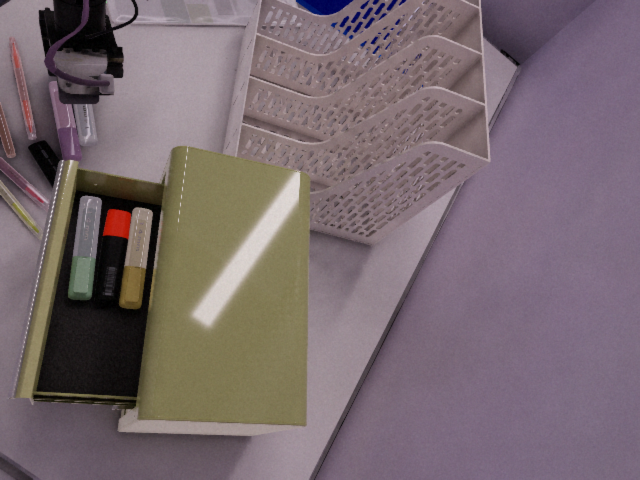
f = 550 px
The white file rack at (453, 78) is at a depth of 0.758m.
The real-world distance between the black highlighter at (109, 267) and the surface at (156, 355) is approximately 0.147m.
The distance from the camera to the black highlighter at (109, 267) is 0.601m.
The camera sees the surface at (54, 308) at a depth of 0.581m.
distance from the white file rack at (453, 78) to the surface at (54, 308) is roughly 0.574m
